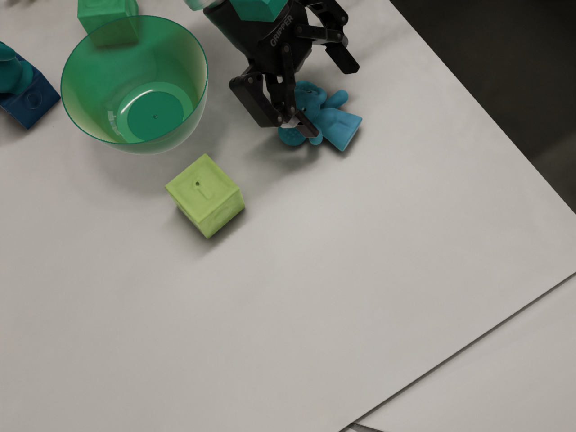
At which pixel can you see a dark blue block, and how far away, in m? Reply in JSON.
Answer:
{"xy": [42, 92], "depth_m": 0.626}

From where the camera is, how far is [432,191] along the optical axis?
0.596 meters

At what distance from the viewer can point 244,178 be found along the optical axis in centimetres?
61.1

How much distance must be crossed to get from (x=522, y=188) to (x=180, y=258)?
0.371 meters

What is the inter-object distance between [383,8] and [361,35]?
48mm

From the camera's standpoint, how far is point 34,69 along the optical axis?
604 mm

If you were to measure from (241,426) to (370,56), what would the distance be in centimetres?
43.3

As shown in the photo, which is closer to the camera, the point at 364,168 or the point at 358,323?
the point at 358,323

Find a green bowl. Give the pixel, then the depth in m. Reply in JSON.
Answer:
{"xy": [159, 61], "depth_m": 0.634}

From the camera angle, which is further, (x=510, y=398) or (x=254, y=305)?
(x=254, y=305)

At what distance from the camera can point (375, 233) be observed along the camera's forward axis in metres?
0.583

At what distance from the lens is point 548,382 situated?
173 millimetres

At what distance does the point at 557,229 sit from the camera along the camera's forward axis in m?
0.576

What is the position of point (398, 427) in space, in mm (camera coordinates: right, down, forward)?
(59, 113, 298)

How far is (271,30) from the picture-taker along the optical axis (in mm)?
502

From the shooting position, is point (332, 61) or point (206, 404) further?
point (332, 61)

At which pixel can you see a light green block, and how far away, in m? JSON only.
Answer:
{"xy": [210, 199], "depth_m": 0.548}

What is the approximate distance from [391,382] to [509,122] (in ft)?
3.181

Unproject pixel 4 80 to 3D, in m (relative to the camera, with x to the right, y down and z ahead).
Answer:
(-0.293, -0.140, 0.574)

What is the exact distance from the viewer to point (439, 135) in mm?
617
